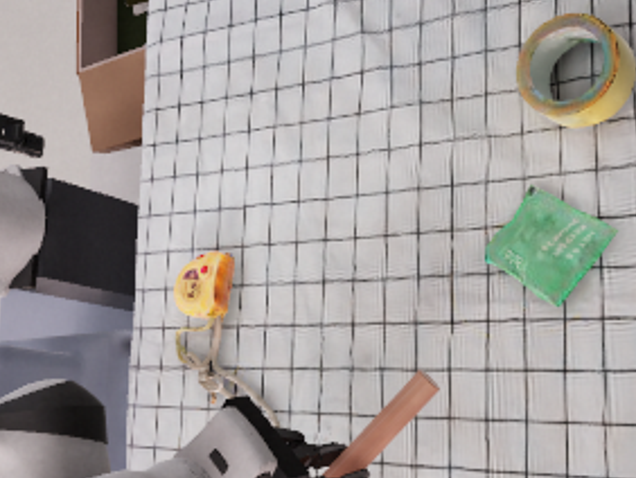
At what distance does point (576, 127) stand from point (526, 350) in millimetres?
221

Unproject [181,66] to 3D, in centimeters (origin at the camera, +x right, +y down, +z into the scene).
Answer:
(-17.6, -22.3, 132.4)

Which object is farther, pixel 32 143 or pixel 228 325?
pixel 228 325

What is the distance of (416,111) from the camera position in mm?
1124

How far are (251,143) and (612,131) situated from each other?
43.1 cm

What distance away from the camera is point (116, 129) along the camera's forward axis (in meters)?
1.733

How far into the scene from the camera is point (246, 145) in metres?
1.242

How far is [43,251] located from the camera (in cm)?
140.2

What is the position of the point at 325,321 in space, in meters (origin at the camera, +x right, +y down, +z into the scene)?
(0.008, 0.089, 1.137)

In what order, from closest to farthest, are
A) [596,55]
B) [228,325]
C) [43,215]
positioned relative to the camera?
[596,55] < [228,325] < [43,215]

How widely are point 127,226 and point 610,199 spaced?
0.789 meters

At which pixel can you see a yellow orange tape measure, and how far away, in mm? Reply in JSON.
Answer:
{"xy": [206, 298], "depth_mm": 1184}

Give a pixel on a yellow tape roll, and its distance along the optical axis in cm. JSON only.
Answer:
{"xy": [546, 46], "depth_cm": 102.0}

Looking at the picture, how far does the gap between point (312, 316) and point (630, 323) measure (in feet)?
1.128

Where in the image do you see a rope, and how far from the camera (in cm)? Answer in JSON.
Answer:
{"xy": [213, 355], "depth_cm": 120.2}

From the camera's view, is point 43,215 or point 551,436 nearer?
point 551,436

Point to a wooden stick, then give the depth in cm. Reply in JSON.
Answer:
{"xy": [425, 384], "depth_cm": 97.1}

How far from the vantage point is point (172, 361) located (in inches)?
48.88

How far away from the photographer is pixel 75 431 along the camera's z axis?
83.9 centimetres

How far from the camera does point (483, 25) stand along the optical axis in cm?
109.9

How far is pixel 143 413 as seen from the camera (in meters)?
1.251

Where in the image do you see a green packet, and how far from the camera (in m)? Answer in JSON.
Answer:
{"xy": [555, 251], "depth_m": 0.995}
